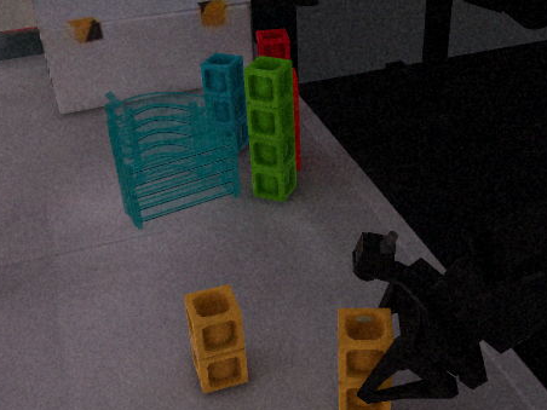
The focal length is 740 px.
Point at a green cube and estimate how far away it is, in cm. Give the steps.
Pixel: (269, 71)
Edges: (268, 57), (268, 106)
Span in the image = 106 − 57 = 49 px
Actual span ≈ 6.2 cm
Distance = focal length × actual span / span in the image = 740 × 6.2 / 49 = 93.6 cm
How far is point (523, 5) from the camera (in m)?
1.16
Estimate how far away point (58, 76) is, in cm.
115.7
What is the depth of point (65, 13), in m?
1.17
